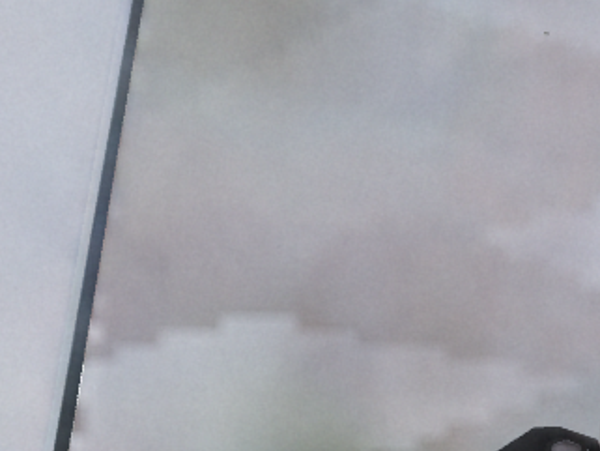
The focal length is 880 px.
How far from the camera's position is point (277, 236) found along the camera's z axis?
0.993 ft

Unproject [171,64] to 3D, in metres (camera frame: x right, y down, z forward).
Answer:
(-0.036, -0.049, 0.290)

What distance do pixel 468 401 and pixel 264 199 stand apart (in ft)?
0.338

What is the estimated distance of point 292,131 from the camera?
0.294m

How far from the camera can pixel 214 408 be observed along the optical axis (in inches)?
12.51

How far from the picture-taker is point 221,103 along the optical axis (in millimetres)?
292

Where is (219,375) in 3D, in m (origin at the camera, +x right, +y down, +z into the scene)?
(-0.025, 0.051, 0.315)

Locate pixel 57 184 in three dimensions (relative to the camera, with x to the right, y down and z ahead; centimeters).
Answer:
(-7.0, -1.2, 30.0)

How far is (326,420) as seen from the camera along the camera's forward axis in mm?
319

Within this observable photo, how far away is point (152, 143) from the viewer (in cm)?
29.6

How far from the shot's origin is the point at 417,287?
30.7cm

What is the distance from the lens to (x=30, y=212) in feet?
0.990

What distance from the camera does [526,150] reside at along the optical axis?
294 mm
